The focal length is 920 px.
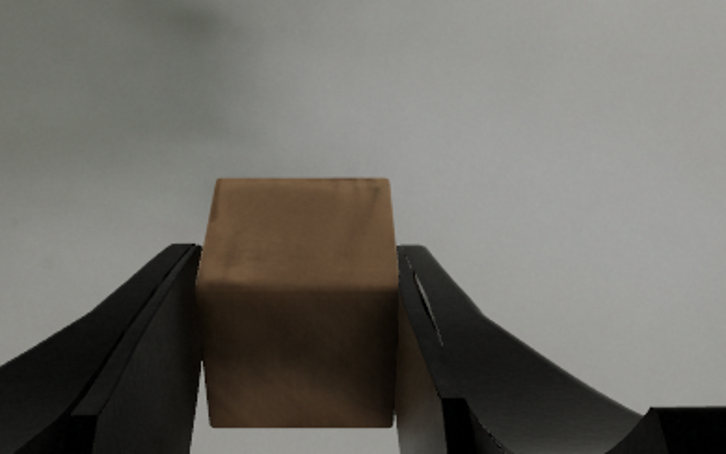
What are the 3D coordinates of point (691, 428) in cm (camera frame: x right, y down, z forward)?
(1.4, 0.8, 4.0)

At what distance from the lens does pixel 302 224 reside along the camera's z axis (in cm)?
14.2

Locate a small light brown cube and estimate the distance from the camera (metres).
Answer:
(300, 302), 0.131 metres

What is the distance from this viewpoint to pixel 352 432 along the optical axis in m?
0.26

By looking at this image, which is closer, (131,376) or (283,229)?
(131,376)

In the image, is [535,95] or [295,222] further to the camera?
[535,95]

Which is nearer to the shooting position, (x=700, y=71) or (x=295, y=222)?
(x=295, y=222)

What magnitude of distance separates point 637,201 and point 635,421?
0.15 m

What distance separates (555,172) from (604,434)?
148 mm

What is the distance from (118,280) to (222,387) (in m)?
0.10

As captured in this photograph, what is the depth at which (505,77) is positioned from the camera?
20.5cm

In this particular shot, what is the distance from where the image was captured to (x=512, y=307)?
0.796ft

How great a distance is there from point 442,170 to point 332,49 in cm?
4.1

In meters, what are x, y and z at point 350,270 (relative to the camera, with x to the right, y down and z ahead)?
(-0.002, 0.006, 0.133)

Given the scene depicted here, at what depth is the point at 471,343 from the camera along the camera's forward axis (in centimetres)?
10.6

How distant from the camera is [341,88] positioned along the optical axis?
20.3 centimetres

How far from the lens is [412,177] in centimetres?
21.8

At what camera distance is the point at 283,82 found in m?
0.20
